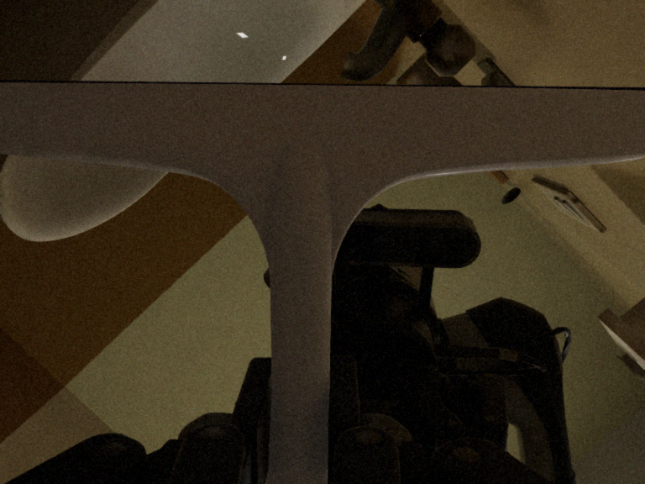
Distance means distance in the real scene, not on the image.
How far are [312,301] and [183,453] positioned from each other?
0.133 ft

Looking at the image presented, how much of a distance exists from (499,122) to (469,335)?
14.56 inches

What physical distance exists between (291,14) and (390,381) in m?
0.471

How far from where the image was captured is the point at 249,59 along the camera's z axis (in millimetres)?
710

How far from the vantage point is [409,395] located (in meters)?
0.303

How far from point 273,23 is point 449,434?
1.754ft

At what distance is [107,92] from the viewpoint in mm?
148

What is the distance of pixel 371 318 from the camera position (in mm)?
353

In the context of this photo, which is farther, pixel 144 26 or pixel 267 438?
pixel 144 26

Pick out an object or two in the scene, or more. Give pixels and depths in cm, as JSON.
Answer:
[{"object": "wall switch plate", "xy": [575, 202], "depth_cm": 91.2}, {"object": "basin tap", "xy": [380, 44], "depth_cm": 49.3}]

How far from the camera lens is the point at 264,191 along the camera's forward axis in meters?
0.135

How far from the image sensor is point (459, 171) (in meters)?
0.138

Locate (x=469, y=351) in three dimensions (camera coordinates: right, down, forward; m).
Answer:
(0.095, 0.070, 0.387)

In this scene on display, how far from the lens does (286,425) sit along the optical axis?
0.461 feet

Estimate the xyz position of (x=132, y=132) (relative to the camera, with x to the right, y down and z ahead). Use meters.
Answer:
(-0.045, -0.026, 0.142)

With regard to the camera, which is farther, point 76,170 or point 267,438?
point 76,170

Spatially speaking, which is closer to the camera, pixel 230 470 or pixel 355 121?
pixel 230 470

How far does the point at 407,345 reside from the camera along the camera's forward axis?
35.2 centimetres
